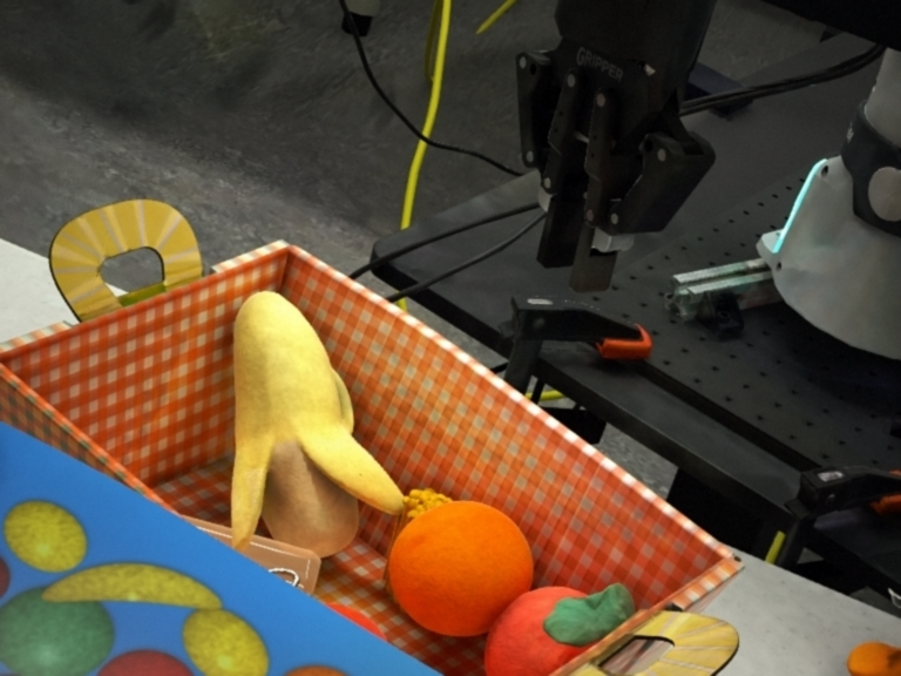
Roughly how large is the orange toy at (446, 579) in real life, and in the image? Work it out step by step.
Physical span ≈ 5.8 cm
Endpoints: (410, 616), (508, 517)
Span in pixels = √((508 - 410)² + (616 - 517)²) = 139 px
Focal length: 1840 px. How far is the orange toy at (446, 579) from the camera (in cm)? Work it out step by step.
Distance = focal length × physical span / span in pixels = 1840 × 5.8 / 139 = 76.8 cm
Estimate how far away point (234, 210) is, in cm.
280.8
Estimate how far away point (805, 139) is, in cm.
167.6
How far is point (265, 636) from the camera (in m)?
0.519
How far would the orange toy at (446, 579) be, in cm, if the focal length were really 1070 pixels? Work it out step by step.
Distance = focal length × physical span / span in pixels = 1070 × 5.8 / 139 = 44.6 cm
